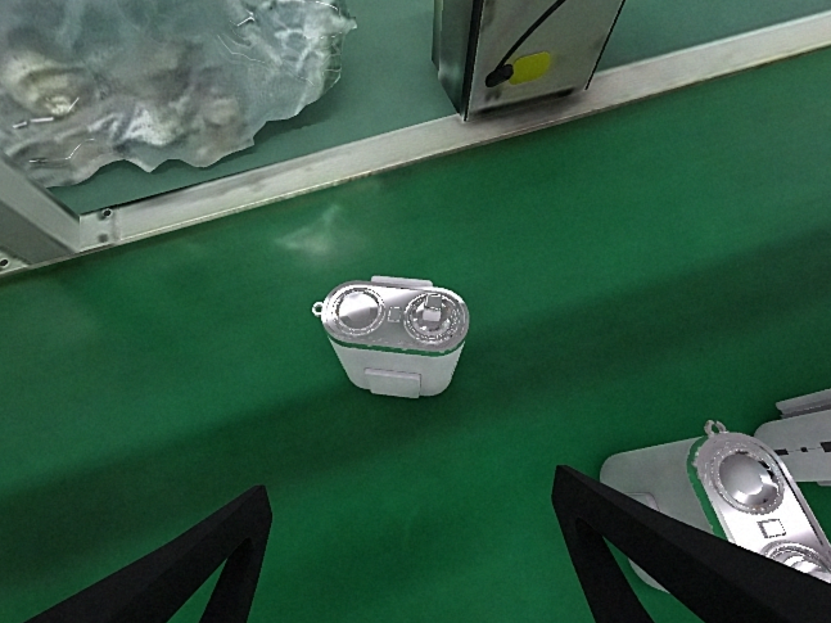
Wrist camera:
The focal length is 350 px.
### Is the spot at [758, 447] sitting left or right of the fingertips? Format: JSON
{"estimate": "right"}

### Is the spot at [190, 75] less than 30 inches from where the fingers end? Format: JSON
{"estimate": true}

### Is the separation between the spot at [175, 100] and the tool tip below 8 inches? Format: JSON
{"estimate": false}

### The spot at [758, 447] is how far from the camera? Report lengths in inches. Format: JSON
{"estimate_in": 5.7}

